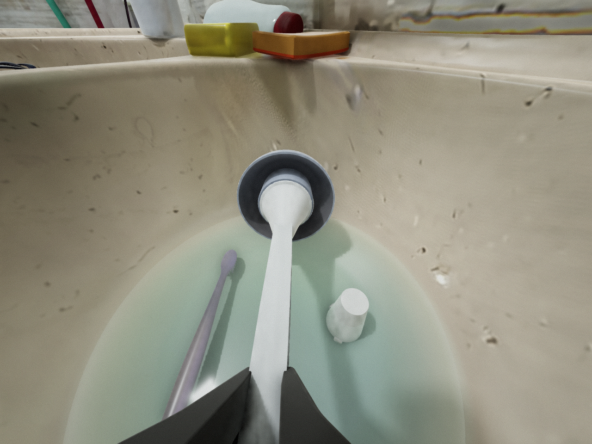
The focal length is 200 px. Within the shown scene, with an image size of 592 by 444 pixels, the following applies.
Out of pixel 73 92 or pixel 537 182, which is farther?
pixel 73 92

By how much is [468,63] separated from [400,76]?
0.05 meters

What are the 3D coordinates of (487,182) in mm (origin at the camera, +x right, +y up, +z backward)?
(165, 34, -168)

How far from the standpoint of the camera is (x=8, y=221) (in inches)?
5.68

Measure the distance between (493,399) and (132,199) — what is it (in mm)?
345

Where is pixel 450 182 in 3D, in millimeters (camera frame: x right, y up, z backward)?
(150, 38, -191)

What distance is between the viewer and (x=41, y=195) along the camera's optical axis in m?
0.16

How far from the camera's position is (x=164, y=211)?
0.23 metres

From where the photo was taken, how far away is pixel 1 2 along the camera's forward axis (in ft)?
2.28

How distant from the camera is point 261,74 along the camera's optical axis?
22.2 cm

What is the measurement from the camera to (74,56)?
418 mm

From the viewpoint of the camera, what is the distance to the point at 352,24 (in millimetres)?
254

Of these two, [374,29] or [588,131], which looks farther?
[374,29]

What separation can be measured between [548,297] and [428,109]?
0.577ft

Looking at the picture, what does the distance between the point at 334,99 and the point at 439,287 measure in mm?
229

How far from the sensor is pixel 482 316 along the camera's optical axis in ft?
0.51
